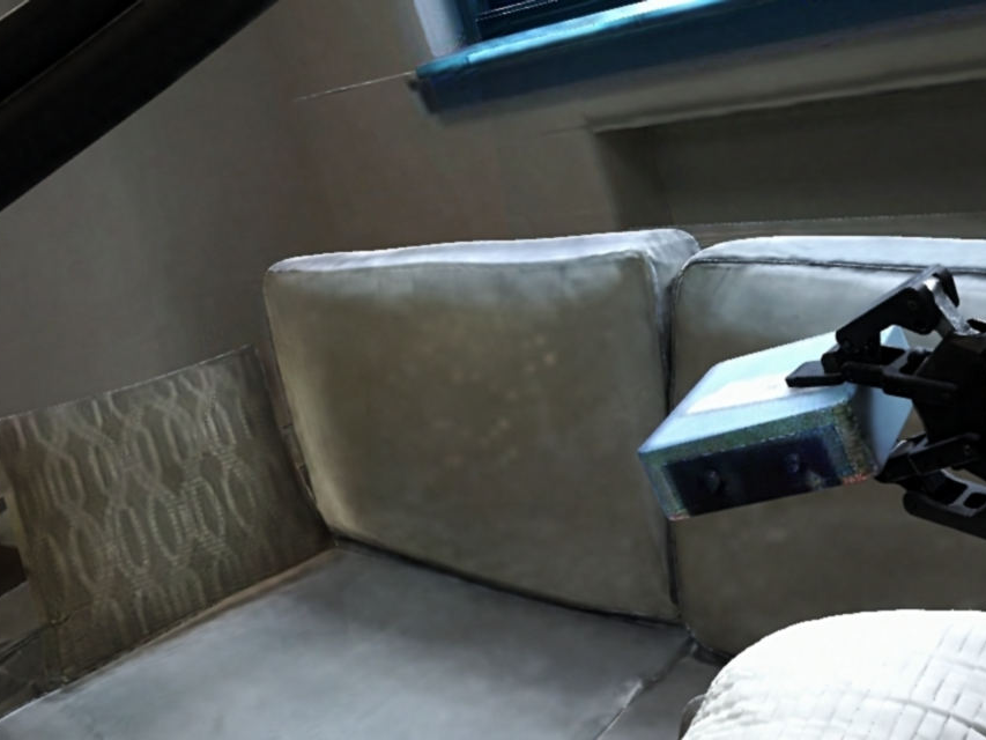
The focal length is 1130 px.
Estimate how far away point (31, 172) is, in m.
0.065
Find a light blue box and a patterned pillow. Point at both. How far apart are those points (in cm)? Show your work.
Light blue box: at (689, 456), depth ≈ 58.7 cm
Patterned pillow: at (124, 557), depth ≈ 173.1 cm
Gap in the image plane ≈ 75.8 cm
Depth gap = 173.1 − 58.7 = 114.4 cm
Distance = √(gap in the image plane² + depth gap²) = √(75.8² + 114.4²) = 137.2 cm
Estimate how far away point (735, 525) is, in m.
1.258
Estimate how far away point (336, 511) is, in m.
1.959
